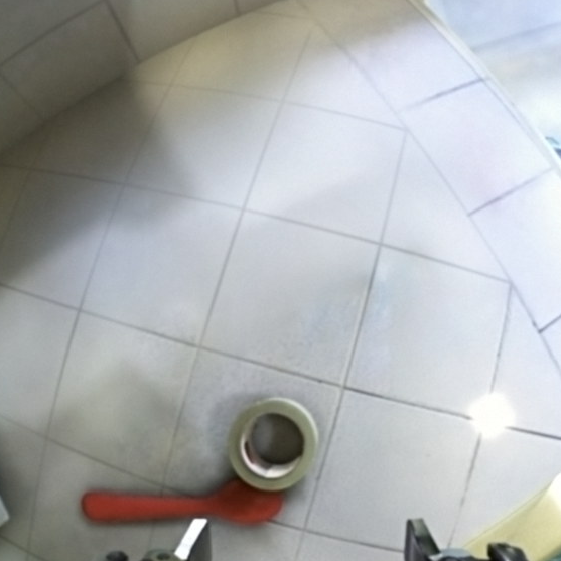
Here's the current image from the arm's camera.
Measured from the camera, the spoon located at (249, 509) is 28.0 centimeters away.
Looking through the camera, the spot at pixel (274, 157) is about 35.3 centimeters away.
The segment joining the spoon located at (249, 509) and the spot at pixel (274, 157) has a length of 26.6 centimeters.
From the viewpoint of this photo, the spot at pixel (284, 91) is 36.9 centimeters away.
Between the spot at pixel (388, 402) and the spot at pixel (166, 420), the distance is 16.1 centimeters.
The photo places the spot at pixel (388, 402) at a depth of 30.1 centimeters.
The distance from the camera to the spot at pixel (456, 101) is 35.7 centimeters.
